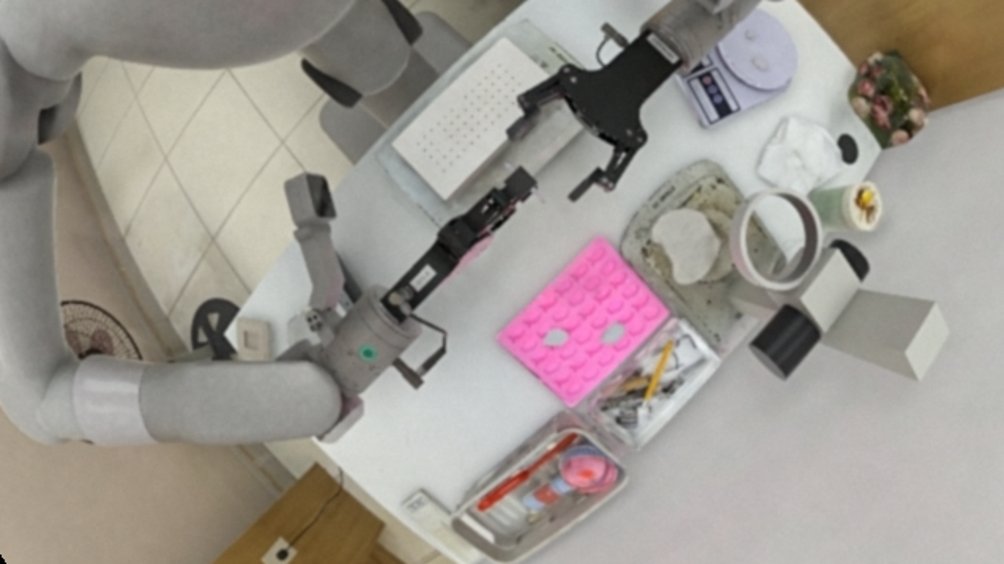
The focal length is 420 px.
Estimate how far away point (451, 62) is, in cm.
107.0
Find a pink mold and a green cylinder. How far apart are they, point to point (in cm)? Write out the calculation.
Pink mold: pixel (582, 311), depth: about 56.1 cm
Green cylinder: pixel (858, 213), depth: about 43.7 cm
Offset in the image plane: about 38.6 cm
Depth offset = 56.1 - 43.7 = 12.4 cm
Distance = sqrt(offset in the image plane^2 + depth offset^2) = sqrt(38.6^2 + 12.4^2) = 40.5 cm
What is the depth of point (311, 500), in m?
1.187
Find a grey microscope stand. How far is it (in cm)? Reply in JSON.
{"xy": [894, 326], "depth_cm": 22.7}
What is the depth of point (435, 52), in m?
1.072
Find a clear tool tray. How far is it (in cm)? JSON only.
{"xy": [678, 361], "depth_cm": 56.2}
